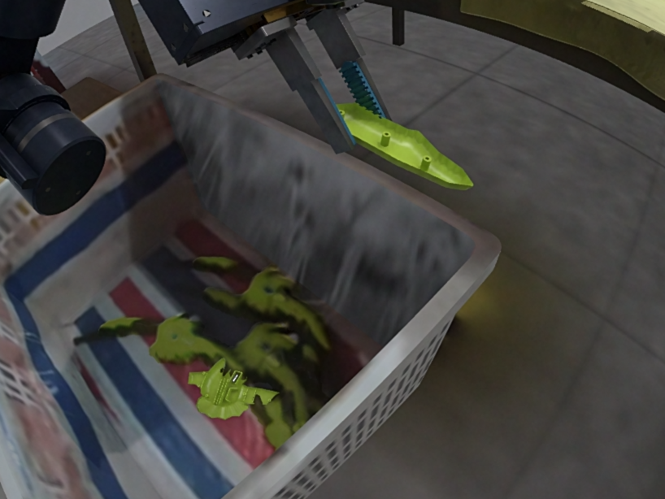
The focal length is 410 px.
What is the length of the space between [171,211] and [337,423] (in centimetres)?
85.6

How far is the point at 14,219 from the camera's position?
0.699 meters

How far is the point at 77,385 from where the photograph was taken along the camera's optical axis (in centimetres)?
72.7

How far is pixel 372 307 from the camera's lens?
73.8cm

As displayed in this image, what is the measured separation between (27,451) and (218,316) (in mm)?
538

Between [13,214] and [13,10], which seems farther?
[13,214]

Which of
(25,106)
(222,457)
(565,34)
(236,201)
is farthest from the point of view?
(236,201)

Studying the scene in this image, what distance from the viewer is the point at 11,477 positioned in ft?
0.991

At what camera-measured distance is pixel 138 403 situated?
75.9 centimetres

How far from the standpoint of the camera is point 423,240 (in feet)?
1.717

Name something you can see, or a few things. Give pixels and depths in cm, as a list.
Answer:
- lime-green plastic shell (361,126): 27.2 cm

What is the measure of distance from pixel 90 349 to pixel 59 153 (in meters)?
0.793

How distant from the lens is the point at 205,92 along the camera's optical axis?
2.399ft

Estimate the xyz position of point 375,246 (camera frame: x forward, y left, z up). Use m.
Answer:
(0.615, -0.064, 0.004)

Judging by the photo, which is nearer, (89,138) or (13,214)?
(89,138)

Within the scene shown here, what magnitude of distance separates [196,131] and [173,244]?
0.338m

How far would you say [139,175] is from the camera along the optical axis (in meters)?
0.907

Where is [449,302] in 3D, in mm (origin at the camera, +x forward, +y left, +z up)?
(405, -120, -53)
